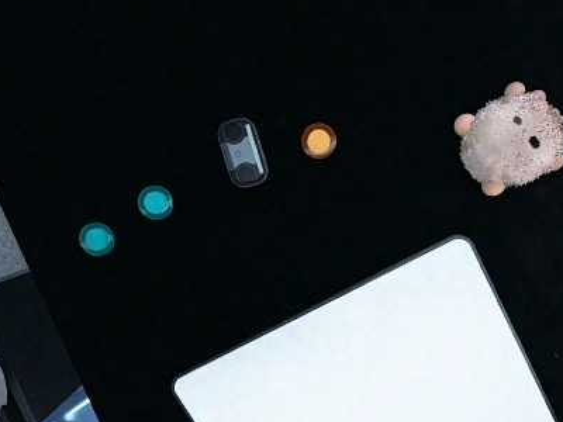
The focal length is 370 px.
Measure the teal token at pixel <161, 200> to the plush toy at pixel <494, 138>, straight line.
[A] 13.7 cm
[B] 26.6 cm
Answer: B
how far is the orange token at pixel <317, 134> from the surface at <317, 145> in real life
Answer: 0.9 cm
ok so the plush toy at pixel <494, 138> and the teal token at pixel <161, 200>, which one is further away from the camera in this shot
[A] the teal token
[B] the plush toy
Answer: A
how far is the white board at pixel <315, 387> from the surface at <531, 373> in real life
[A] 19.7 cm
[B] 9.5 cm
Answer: A
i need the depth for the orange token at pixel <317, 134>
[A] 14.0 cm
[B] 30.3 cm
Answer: B
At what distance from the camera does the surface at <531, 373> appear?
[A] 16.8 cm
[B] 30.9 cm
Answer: B
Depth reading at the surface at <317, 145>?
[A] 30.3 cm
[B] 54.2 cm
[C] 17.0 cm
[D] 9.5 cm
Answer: A
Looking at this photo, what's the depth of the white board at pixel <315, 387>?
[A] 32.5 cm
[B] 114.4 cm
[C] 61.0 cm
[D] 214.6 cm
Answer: A
